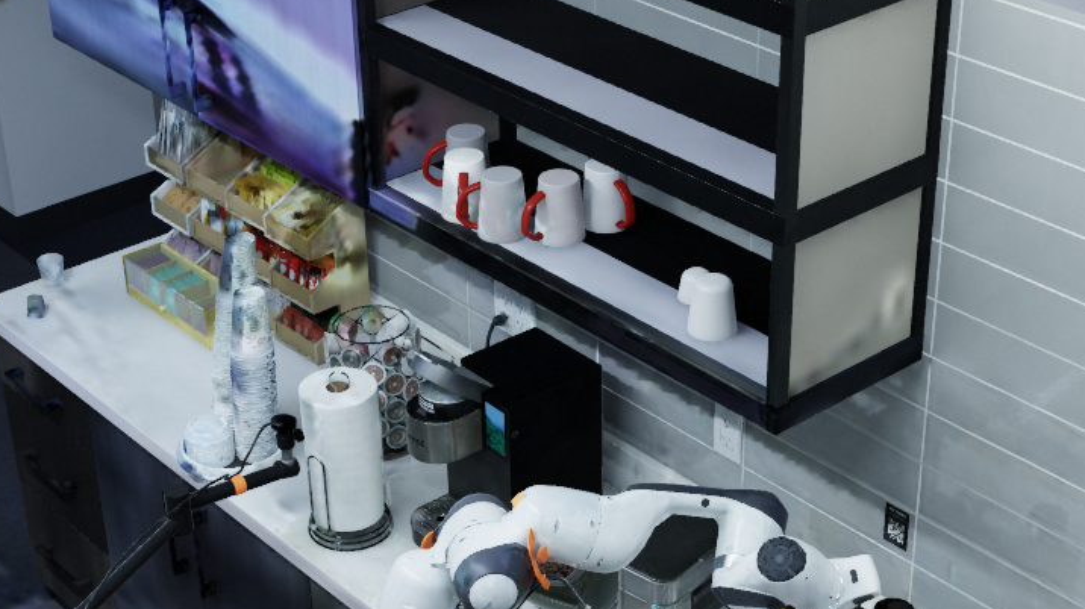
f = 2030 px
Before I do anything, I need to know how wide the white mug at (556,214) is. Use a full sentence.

In reality, the white mug at (556,214) is 0.11 m wide.

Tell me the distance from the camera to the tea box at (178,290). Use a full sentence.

Looking through the camera, the tea box at (178,290) is about 4.57 m away.

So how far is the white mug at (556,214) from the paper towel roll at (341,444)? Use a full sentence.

The white mug at (556,214) and the paper towel roll at (341,444) are 0.62 m apart.

